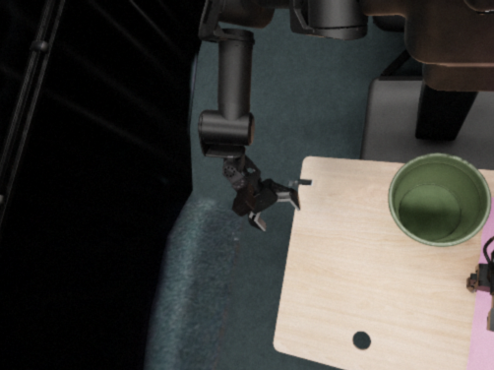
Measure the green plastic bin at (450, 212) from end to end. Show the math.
Physical size ≈ 21.6 cm
Edge pixels: (418, 241), (460, 157)
Size in the image = sqrt((460 - 418)^2 + (241 - 157)^2) = 94 px
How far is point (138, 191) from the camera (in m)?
1.606
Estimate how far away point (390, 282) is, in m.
1.008
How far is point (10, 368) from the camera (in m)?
1.168
